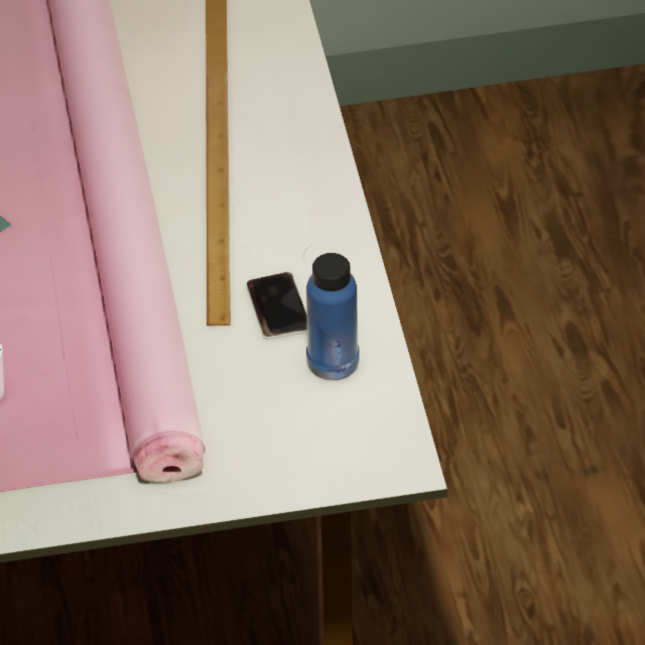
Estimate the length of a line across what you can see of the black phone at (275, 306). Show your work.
Physical span ≈ 9.1 cm
Edges: (255, 313), (301, 298)
Span in pixels = √((301 − 255)² + (313 − 298)²) = 48 px
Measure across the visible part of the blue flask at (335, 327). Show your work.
Physical span ≈ 8.8 cm
Edges: (307, 327), (357, 327)
Span in pixels = 357 − 307 = 50 px
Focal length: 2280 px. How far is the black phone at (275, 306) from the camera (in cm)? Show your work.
Distance = focal length × physical span / span in pixels = 2280 × 9.1 / 48 = 432.2 cm
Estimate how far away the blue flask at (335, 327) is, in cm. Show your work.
Distance = focal length × physical span / span in pixels = 2280 × 8.8 / 50 = 401.3 cm
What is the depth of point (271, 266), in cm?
427.8
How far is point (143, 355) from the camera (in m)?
3.995
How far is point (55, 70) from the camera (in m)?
4.690
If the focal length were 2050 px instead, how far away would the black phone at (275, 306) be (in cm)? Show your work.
Distance = focal length × physical span / span in pixels = 2050 × 9.1 / 48 = 388.6 cm
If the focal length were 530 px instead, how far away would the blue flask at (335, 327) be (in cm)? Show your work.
Distance = focal length × physical span / span in pixels = 530 × 8.8 / 50 = 93.3 cm
